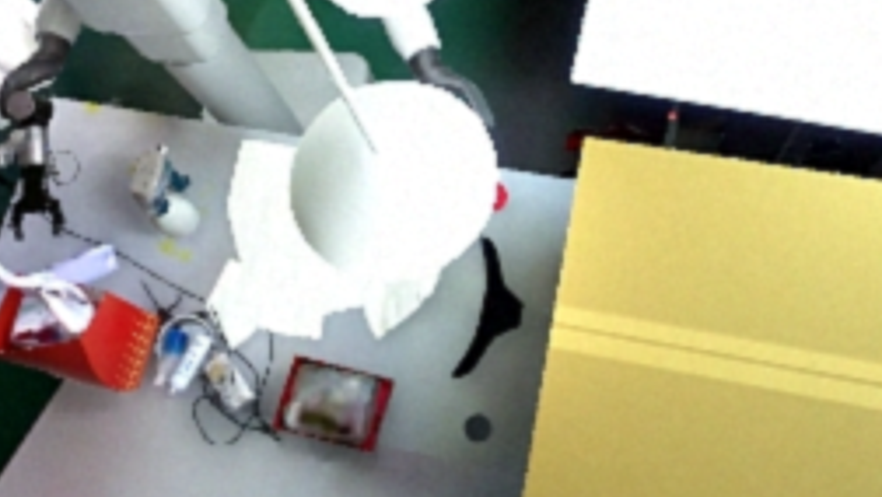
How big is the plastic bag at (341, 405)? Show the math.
Physical size ≈ 17.5 cm
Edge pixels: (291, 395), (376, 412)
Size in pixels = √((376 - 291)² + (412 - 395)²) = 87 px
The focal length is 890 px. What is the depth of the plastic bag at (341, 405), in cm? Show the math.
Distance = focal length × physical size / size in pixels = 890 × 17.5 / 87 = 179.0 cm
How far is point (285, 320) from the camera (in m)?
1.898
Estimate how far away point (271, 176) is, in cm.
201.7
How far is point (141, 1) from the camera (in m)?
1.625
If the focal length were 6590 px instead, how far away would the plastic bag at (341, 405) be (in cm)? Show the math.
Distance = focal length × physical size / size in pixels = 6590 × 17.5 / 87 = 1325.6 cm
